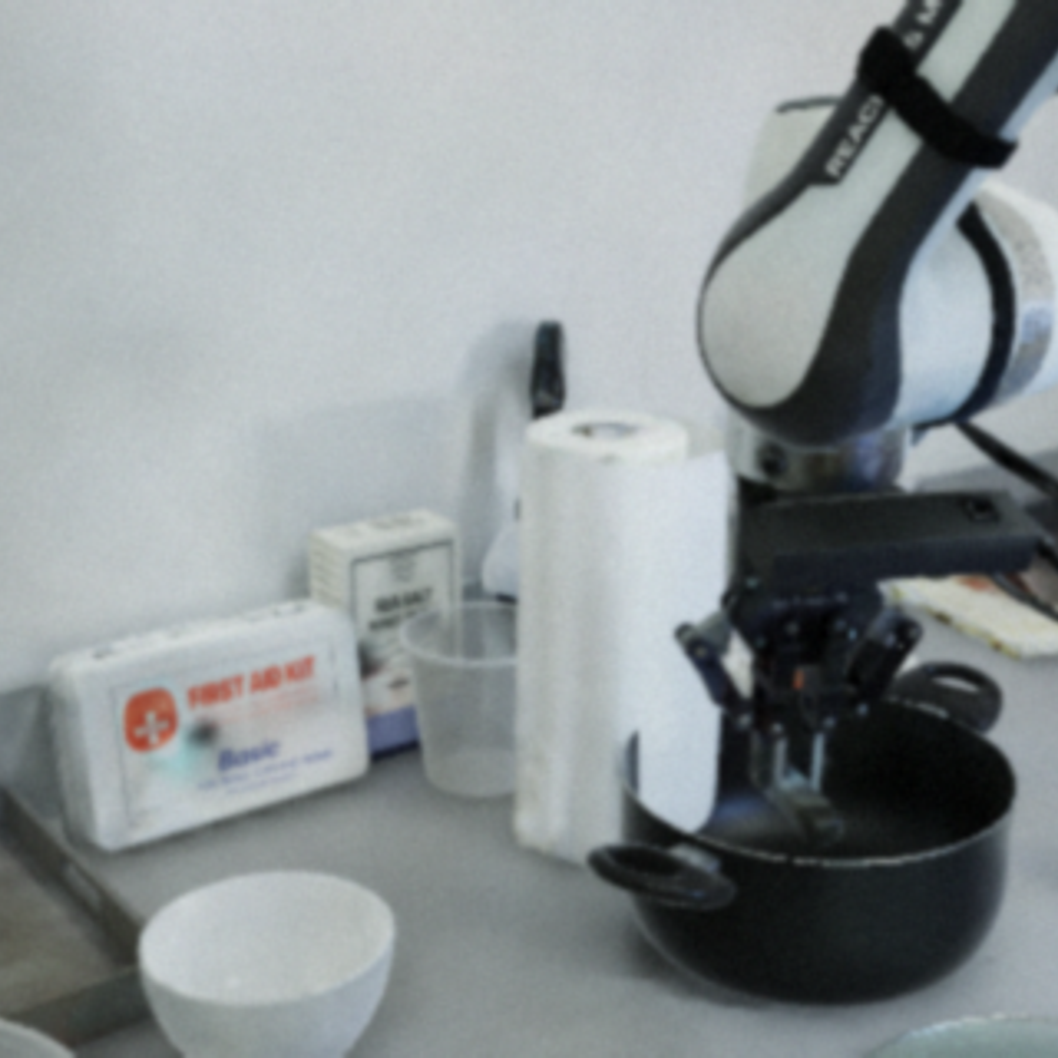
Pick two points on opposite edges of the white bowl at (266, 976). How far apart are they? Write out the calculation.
Real size ≈ 12.5 cm
Edges: (138, 965), (389, 965)
Size in pixels = 389 - 138 = 251 px
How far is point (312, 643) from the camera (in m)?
1.209
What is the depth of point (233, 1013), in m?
0.861
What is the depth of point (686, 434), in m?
1.134
